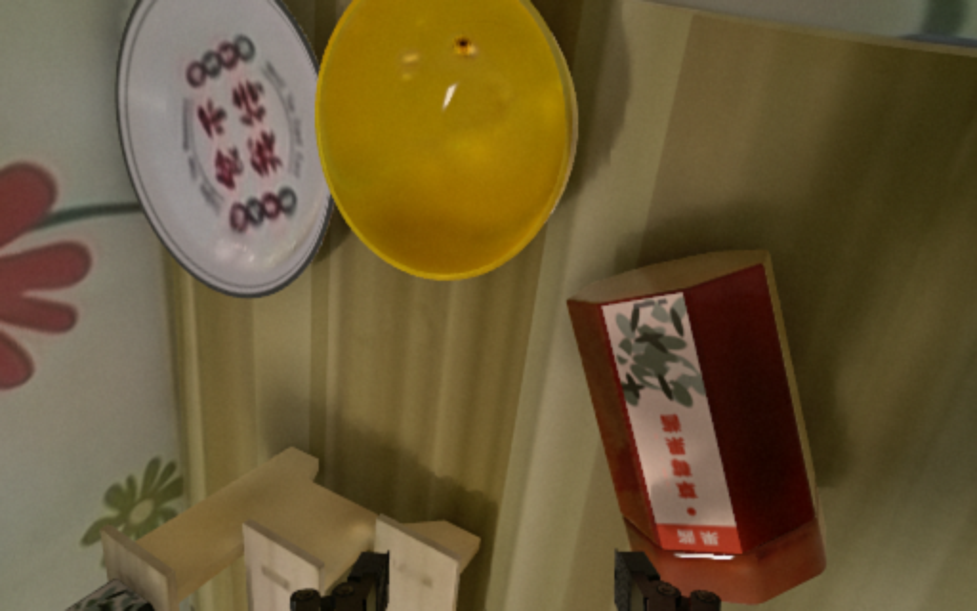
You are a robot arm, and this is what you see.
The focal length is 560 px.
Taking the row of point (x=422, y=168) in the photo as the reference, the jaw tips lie below it.
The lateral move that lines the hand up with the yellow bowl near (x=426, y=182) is 0.035 m left.
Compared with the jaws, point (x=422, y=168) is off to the left.
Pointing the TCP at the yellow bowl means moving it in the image up.
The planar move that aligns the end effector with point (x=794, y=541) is 0.099 m right and 0.006 m up.
